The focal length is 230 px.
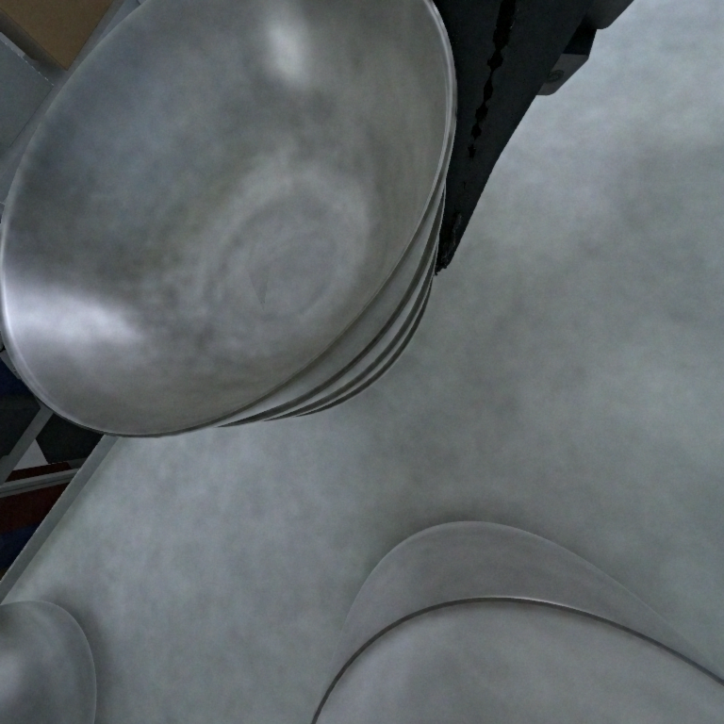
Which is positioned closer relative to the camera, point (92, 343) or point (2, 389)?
point (92, 343)

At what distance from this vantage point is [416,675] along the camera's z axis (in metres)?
0.050

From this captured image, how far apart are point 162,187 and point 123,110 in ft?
0.069

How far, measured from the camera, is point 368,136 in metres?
0.076

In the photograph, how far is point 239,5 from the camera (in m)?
0.068

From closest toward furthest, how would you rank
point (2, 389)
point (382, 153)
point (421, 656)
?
point (421, 656) → point (382, 153) → point (2, 389)

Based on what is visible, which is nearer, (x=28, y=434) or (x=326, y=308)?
(x=326, y=308)

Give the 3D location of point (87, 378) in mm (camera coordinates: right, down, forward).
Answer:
(-73, 4, 62)

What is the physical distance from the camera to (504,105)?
63 mm

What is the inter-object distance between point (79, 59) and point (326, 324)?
4.531ft

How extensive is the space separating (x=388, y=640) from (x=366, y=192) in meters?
0.136

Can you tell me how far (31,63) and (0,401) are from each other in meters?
1.307

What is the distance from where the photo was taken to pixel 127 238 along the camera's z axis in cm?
8.9

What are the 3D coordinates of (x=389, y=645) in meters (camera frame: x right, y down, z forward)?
(0.007, 0.073, 0.060)

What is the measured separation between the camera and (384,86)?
6.4 cm

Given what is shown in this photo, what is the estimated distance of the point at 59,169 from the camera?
7.5 cm

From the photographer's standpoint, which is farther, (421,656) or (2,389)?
(2,389)

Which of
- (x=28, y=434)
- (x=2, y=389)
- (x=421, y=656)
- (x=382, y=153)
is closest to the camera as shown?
(x=421, y=656)

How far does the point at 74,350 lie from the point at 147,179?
0.234 feet

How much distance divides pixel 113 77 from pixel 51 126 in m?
0.025

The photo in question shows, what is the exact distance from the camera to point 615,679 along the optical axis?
43 millimetres

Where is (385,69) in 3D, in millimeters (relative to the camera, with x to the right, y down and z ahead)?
(6, -77, 61)

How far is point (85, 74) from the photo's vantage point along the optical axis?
71mm
